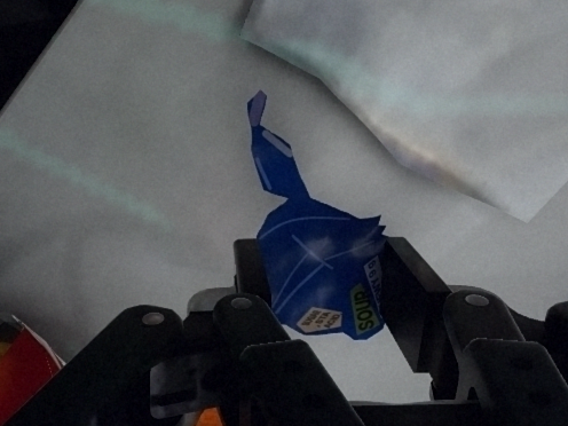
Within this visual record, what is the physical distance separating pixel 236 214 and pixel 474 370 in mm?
120

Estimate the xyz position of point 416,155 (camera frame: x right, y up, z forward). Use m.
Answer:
(0.042, 0.018, 0.201)

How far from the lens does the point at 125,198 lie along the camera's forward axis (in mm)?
200

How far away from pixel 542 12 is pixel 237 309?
13.9 cm

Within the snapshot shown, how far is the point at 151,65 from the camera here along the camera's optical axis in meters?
0.187

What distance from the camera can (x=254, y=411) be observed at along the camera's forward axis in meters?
0.097

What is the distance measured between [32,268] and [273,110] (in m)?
0.105

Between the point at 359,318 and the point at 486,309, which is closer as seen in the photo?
the point at 486,309

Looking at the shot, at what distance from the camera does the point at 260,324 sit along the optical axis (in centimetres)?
11.3

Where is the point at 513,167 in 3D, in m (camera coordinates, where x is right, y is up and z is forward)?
(0.076, 0.014, 0.212)

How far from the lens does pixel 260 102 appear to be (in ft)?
0.494

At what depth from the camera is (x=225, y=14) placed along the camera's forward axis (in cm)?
18.5

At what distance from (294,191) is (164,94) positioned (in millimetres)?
62

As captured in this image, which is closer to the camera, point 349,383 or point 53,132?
point 53,132

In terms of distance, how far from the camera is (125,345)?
4.08 inches

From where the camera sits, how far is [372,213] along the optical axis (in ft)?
0.701

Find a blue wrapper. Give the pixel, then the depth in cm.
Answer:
(315, 282), 16.8 cm
